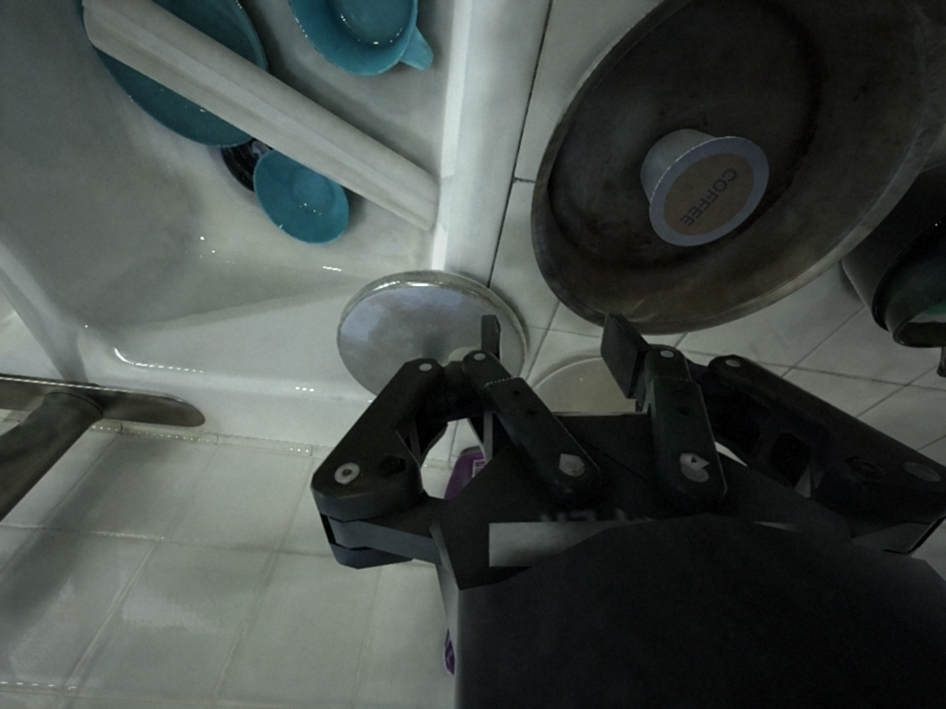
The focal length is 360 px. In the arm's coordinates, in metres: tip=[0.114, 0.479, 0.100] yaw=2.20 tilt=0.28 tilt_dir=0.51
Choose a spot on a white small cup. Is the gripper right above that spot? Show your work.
White small cup: at (696, 195)
Where the gripper would land: (533, 232)
Offset right in the picture ≈ 0.069 m
Offset up in the picture ≈ 0.044 m
Picture right, in the arm's axes = (cos(yaw), sin(yaw)) = (cos(2.20), sin(2.20)) = (-0.589, 0.808)
Picture up, in the arm's axes = (-sin(yaw), cos(yaw)) = (-0.808, -0.589)
Move = offset right · picture right + offset up · picture up = 0.069 · (-0.589, 0.808) + 0.044 · (-0.808, -0.589) = (-0.076, 0.030) m
Goal = tip + move = (0.114, 0.479) + (-0.076, 0.030) = (0.038, 0.509) m
Length of the move = √((-0.076)² + 0.030²) = 0.082 m
Lined up (within 0.02 m)? 0.082 ≥ 0.02, so no
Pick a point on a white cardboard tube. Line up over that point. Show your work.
White cardboard tube: at (256, 111)
Where the gripper would land: (533, 232)
Offset right in the picture ≈ -0.222 m
Offset up in the picture ≈ 0.050 m
Picture right, in the arm's axes = (cos(yaw), sin(yaw)) = (cos(2.20), sin(2.20)) = (-0.589, 0.808)
Picture up, in the arm's axes = (-sin(yaw), cos(yaw)) = (-0.808, -0.589)
Move = offset right · picture right + offset up · picture up = -0.222 · (-0.589, 0.808) + 0.050 · (-0.808, -0.589) = (0.090, -0.209) m
Goal = tip + move = (0.114, 0.479) + (0.090, -0.209) = (0.204, 0.270) m
Length of the move = √(0.090² + (-0.209)²) = 0.228 m
Lined up before moving (within 0.02 m)? 0.228 ≥ 0.02, so no
